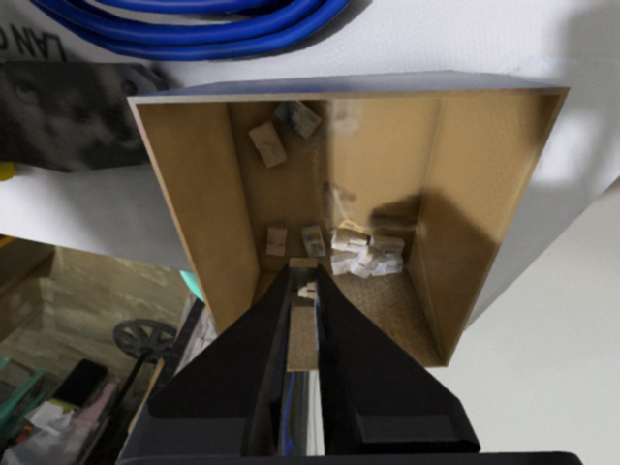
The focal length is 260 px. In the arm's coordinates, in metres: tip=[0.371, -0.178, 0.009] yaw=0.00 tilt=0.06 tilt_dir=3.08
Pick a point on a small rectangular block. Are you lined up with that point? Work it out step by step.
Small rectangular block: pixel (393, 250)
Spot straight below the gripper: (308, 207)
Error right in the picture ≈ 0.057 m
Error up in the picture ≈ -0.025 m
Picture right, in the arm's axes = (cos(yaw), sin(yaw)) = (cos(0.00), sin(0.00)) = (1.000, 0.000)
Picture up, in the arm's axes = (-sin(yaw), cos(yaw)) = (0.000, 1.000)
Move = error right × picture right + error up × picture up = 0.057 × (1.000, 0.000) + (-0.025) × (0.000, 1.000) = (0.057, -0.025) m
New position = tip + move = (0.371, -0.178) + (0.057, -0.025) = (0.428, -0.203) m
Distance to move = √(0.057² + (-0.025)²) = 0.062 m
Lined up (within 0.02 m)? 0.062 ≥ 0.02, so no
